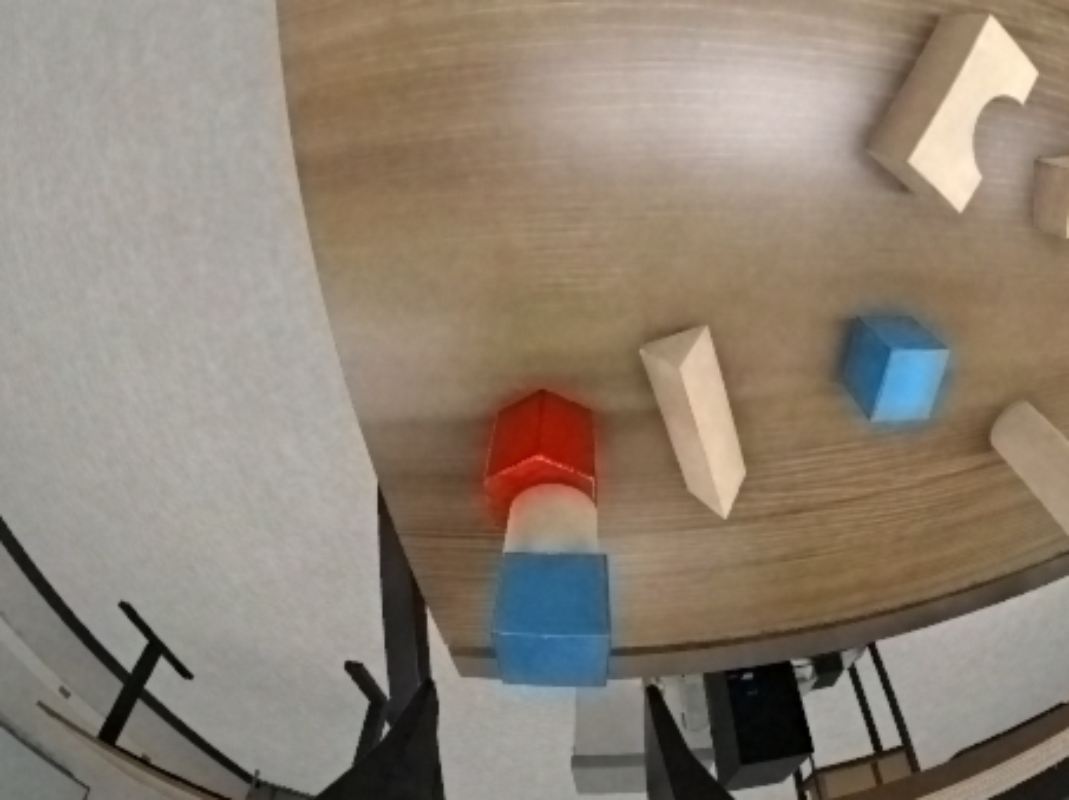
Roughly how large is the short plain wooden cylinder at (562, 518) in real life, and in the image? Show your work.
Actual size ≈ 2.8 cm
Opposite edges: (509, 517), (596, 520)
Size in the image = √((596 - 509)² + (520 - 517)²) = 87 px
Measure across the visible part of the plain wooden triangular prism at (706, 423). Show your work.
Actual size ≈ 2.5 cm
Opposite edges: (670, 435), (731, 415)
Size in the image = √((731 - 670)² + (435 - 415)²) = 64 px
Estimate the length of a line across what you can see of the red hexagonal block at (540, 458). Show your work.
Actual size ≈ 3.7 cm
Opposite edges: (486, 461), (594, 456)
Size in the image = √((594 - 486)² + (461 - 456)²) = 108 px
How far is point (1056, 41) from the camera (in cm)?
13.1
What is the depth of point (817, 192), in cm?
16.7
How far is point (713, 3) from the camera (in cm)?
14.2
